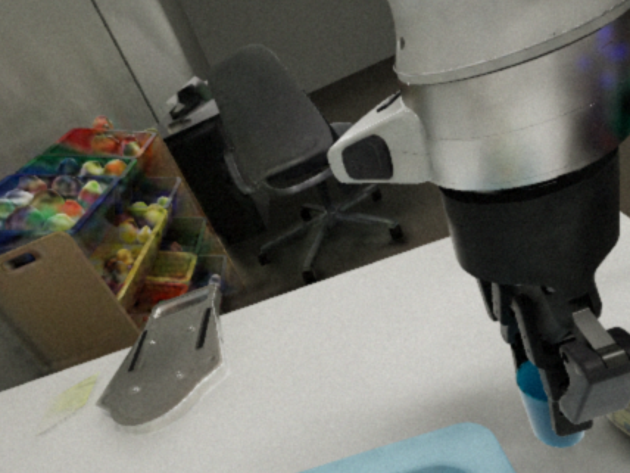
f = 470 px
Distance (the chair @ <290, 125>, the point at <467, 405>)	154.6 cm
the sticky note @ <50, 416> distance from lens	63.4 cm
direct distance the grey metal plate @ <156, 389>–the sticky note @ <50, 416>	20.8 cm
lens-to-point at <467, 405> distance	42.1 cm
